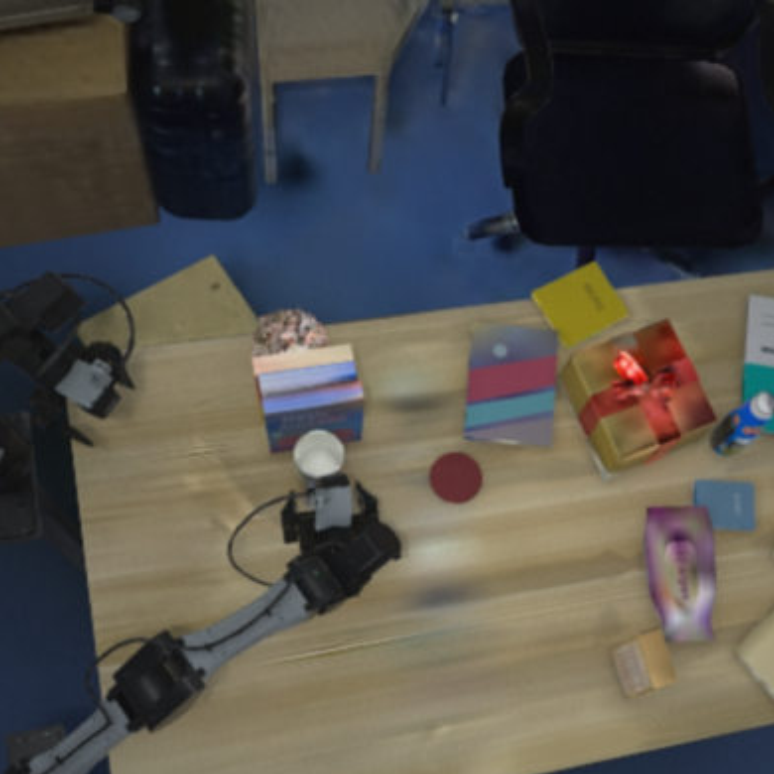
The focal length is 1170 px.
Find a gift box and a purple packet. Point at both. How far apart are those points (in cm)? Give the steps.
Gift box: at (616, 391), depth ≈ 192.3 cm
Purple packet: at (677, 590), depth ≈ 193.9 cm
Offset across the image ≈ 34.4 cm
Depth offset = 193.9 − 192.3 = 1.6 cm
Distance = √(offset across the image² + depth offset²) = √(34.4² + 1.6²) = 34.4 cm
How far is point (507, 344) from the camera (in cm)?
204.1
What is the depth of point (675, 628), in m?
1.935
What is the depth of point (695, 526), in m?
1.971
